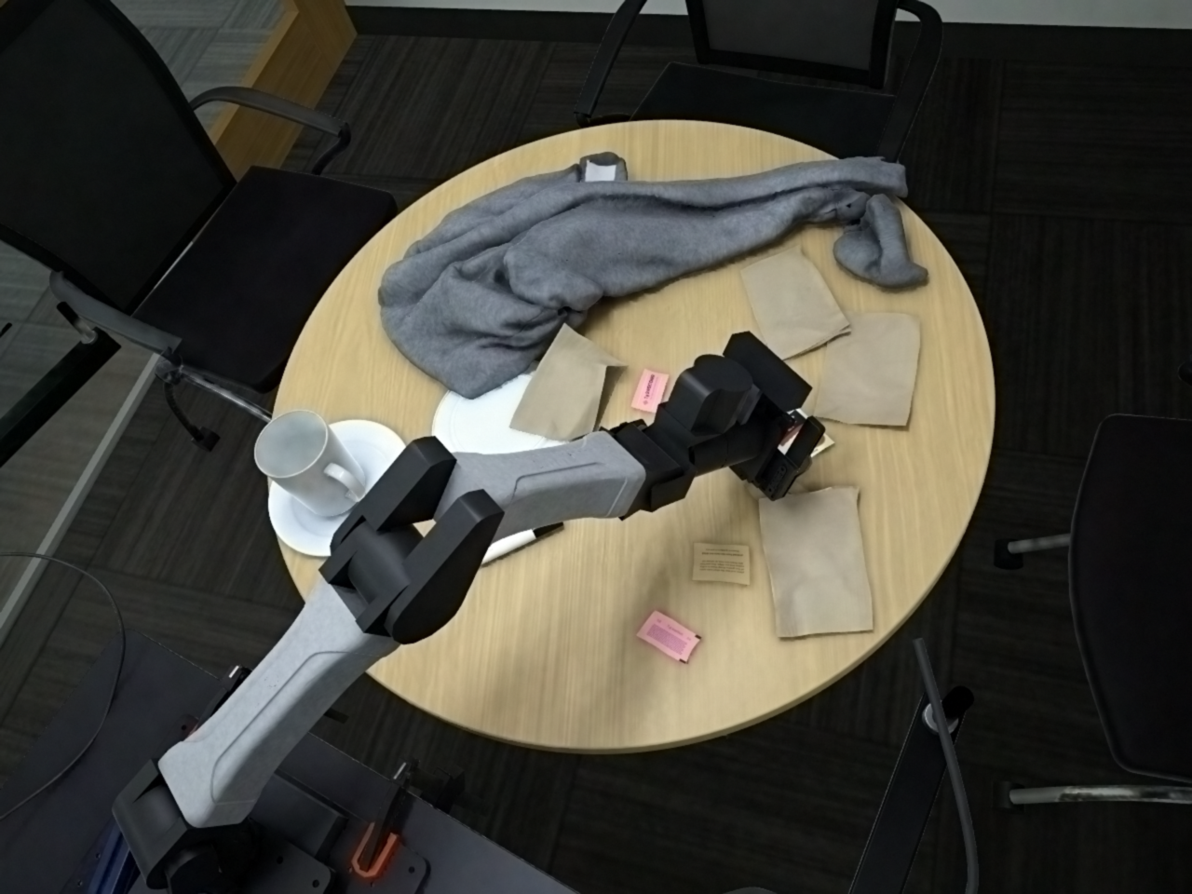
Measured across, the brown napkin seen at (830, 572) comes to 10.1 cm.
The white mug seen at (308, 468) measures 8.3 cm across.
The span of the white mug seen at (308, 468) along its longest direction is 13.9 cm.
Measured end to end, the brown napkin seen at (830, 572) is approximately 15.8 cm.
